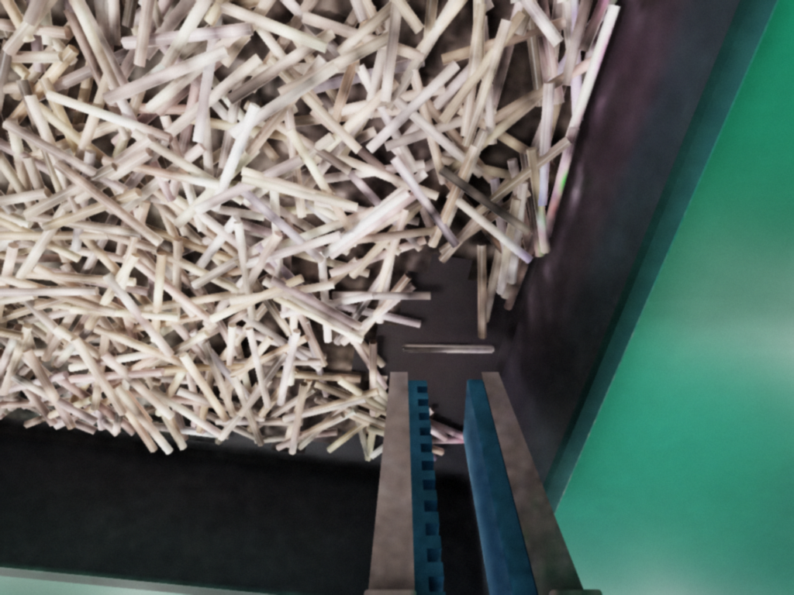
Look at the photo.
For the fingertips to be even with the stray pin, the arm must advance 31 millimeters.
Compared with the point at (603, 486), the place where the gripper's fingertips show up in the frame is higher.
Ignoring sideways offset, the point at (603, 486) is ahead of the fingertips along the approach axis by 35 millimeters.
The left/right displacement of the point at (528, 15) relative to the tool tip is 16 millimeters to the right.
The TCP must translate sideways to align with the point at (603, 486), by 58 millimeters to the right.
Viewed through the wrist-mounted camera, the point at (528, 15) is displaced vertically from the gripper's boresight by 74 millimeters up.
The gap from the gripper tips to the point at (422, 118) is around 62 millimeters.
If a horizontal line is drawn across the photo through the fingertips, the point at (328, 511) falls below it.
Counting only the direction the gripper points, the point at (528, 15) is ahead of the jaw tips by 28 millimeters.
